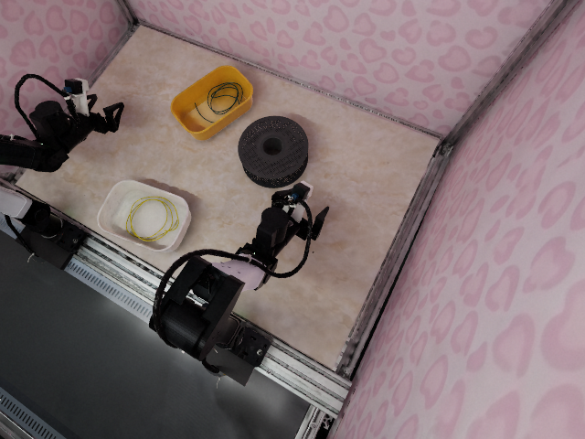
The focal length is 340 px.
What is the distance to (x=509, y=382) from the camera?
314mm

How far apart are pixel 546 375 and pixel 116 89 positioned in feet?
4.23

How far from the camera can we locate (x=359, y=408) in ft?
2.35

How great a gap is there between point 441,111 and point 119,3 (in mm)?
1141

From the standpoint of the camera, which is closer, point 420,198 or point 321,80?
point 420,198

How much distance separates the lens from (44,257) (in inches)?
36.73

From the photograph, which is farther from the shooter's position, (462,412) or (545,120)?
(545,120)

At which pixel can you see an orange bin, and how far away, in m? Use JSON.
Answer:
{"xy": [188, 122], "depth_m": 1.070}

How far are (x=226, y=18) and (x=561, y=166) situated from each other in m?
0.98

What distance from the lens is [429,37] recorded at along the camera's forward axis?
2.616ft

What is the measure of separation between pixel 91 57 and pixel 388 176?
3.626ft

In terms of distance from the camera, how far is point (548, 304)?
12.46 inches

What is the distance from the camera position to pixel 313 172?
39.51 inches

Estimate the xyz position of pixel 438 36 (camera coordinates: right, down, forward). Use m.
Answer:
(0.321, -0.407, 0.784)

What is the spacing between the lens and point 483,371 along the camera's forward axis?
14.15 inches

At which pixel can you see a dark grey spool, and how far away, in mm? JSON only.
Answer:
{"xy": [281, 135], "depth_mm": 968}

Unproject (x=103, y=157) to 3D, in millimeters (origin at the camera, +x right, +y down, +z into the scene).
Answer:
(-598, -195, 1044)

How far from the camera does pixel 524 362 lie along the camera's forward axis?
309mm

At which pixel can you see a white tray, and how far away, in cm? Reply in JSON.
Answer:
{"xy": [130, 189], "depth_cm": 98.2}

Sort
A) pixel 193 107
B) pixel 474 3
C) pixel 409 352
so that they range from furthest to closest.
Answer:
1. pixel 193 107
2. pixel 474 3
3. pixel 409 352
